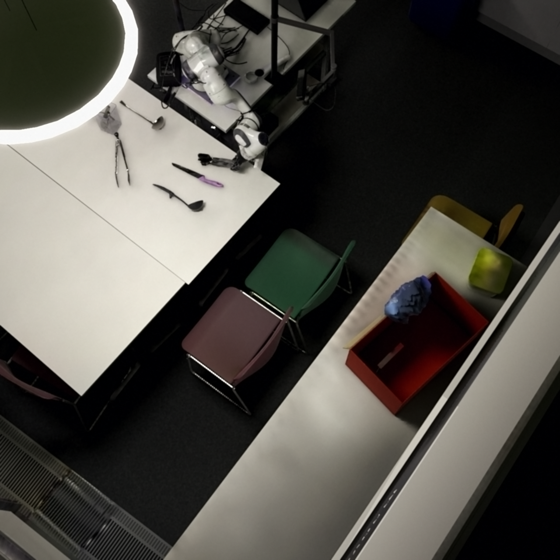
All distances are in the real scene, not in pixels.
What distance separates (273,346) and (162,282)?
65.7cm

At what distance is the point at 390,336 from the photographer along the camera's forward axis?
290.3 cm

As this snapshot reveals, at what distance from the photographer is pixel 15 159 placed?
3760mm

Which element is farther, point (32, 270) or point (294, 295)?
point (294, 295)

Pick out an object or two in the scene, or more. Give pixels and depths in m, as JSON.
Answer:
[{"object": "plum chair", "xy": [218, 328], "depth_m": 3.671}, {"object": "lunch box", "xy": [486, 281], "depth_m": 2.898}, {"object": "green chair", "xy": [297, 274], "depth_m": 3.799}, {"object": "carton", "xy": [386, 362], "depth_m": 2.592}, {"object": "flat black box", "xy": [258, 22], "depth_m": 4.023}]

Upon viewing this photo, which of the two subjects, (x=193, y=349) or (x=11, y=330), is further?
(x=193, y=349)

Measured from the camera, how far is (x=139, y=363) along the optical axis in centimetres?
387.6

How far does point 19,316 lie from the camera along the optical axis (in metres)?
3.415

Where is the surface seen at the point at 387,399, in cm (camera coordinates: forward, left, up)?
(269.4, -42.9, -47.6)

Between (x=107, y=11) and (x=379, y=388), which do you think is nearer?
(x=107, y=11)

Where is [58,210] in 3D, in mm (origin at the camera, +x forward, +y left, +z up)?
(3637, 1189, 375)

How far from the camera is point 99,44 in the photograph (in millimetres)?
1788

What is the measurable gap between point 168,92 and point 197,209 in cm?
78.6

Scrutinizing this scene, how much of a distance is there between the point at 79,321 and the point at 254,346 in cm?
92.0

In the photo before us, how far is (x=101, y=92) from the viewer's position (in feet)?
5.825

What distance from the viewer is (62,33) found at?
5.847 ft

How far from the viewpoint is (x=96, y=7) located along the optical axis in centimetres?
183.4

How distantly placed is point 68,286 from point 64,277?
60mm
